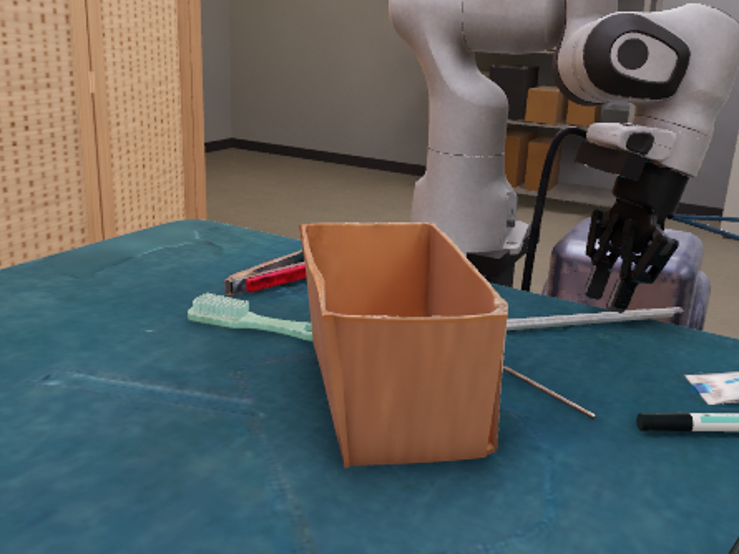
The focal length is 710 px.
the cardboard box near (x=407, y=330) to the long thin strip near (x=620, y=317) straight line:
42.8 centimetres
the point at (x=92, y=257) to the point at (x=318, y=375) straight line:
46.1 centimetres
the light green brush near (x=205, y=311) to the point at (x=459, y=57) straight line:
47.8 centimetres
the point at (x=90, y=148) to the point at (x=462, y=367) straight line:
129.6 centimetres
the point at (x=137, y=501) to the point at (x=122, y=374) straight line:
19.8 centimetres
